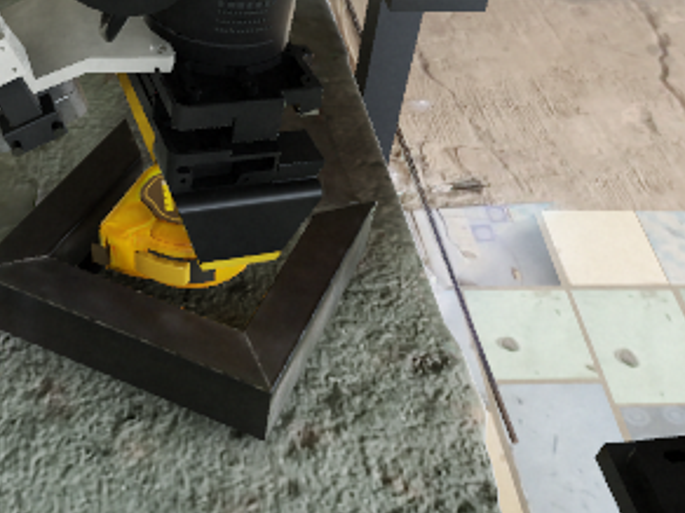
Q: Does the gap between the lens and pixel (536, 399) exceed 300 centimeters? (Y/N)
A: N
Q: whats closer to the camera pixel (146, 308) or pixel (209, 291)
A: pixel (146, 308)
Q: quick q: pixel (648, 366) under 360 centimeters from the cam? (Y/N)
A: Y
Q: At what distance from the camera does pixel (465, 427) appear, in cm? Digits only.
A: 38.0
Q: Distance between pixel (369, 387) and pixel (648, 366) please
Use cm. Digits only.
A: 124.2
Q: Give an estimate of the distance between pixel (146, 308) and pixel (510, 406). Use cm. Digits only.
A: 113.5
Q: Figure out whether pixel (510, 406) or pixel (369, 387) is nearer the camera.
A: pixel (369, 387)
